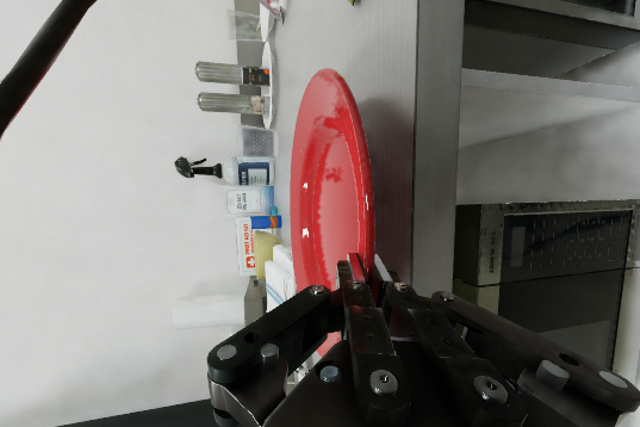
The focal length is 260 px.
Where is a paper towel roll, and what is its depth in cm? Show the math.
Location: (194, 307)
Edge pixels: (208, 295), (210, 326)
Span in pixels = √((210 − 208)² + (326 − 295)²) = 31 px
Real span ≈ 9.9 cm
Distance = focal length × real span ÷ span in pixels = 260 × 9.9 ÷ 31 = 83.0 cm
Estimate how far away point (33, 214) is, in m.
0.807
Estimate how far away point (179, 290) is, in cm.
93.8
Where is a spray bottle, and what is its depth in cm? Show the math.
Location: (244, 172)
Edge pixels: (176, 171), (275, 171)
Span in pixels = 275 − 176 = 99 px
Real span ≈ 30.5 cm
Distance = focal length × real span ÷ span in pixels = 260 × 30.5 ÷ 99 = 80.1 cm
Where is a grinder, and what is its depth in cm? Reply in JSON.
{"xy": [234, 101], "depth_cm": 76.8}
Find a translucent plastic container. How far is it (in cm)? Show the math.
Location: (250, 152)
Edge pixels: (237, 143), (278, 143)
Span in pixels = 278 − 237 = 41 px
Real span ≈ 11.5 cm
Distance = focal length × real span ÷ span in pixels = 260 × 11.5 ÷ 41 = 72.9 cm
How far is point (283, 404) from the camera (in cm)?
6.8
